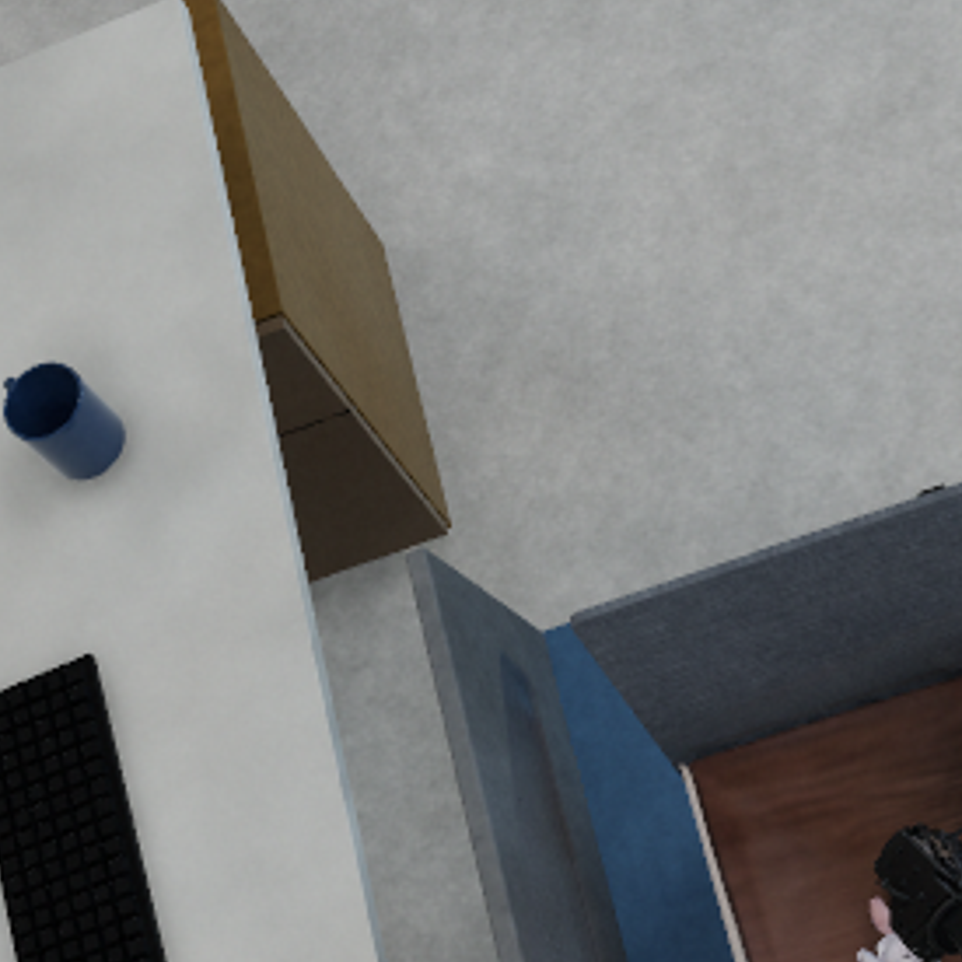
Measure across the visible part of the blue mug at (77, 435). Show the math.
Real size ~ 11.9 cm
Opposite edges: (17, 376), (110, 468)
Apparent size = sqrt((110 - 17)**2 + (468 - 376)**2) = 131 px
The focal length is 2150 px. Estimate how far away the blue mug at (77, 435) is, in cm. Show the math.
Distance from the camera = focal length * real size / apparent size = 2150 * 11.9 / 131 = 195.3 cm
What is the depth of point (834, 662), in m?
1.721
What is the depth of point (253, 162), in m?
2.305
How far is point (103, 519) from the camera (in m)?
2.005
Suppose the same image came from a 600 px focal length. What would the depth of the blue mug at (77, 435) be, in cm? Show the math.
Distance from the camera = focal length * real size / apparent size = 600 * 11.9 / 131 = 54.5 cm
